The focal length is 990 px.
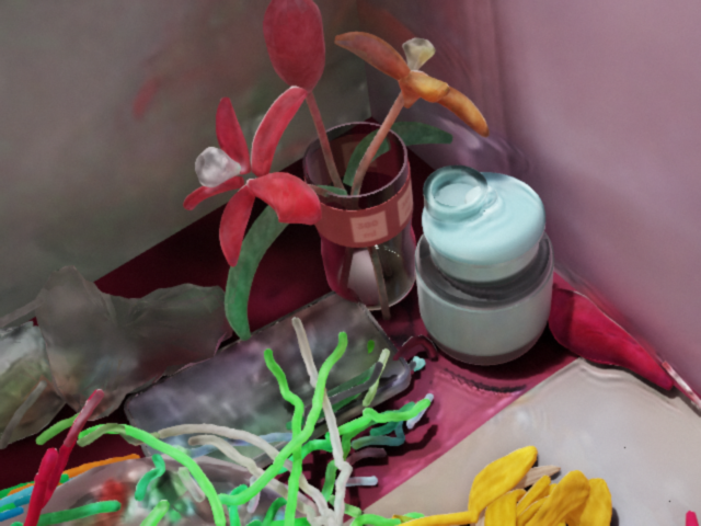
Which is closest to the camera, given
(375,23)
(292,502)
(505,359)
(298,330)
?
(292,502)

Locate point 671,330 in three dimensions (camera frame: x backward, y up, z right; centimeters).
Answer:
(-55.8, -3.8, 18.2)

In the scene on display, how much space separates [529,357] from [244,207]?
8.34 inches

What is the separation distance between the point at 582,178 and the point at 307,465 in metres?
0.226

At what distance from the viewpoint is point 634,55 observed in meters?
0.458

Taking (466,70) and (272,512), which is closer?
(272,512)

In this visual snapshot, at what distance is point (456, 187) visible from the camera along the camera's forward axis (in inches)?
21.94

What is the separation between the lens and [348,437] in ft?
1.824

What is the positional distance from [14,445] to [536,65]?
38.0 cm

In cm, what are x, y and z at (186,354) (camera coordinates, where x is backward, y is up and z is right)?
(-60.4, -5.6, -10.0)

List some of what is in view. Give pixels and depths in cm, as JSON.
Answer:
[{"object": "artificial flowers", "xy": [295, 18], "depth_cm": 49.0}, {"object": "crimson tapered wedge", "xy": [578, 326], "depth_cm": 58.3}, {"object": "round container", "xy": [468, 331], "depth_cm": 56.6}, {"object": "dark grey plastic wrap", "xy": [176, 317], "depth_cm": 60.8}, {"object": "yellow petal", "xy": [546, 482], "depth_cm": 52.8}]

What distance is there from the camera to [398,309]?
2.072 ft

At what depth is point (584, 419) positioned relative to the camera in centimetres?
56.4

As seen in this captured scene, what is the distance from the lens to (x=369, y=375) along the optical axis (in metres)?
0.574

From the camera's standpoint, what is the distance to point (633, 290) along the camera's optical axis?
56.9 cm

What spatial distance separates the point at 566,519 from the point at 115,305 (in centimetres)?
28.8

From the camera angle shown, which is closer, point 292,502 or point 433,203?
point 292,502

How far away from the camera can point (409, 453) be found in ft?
1.862
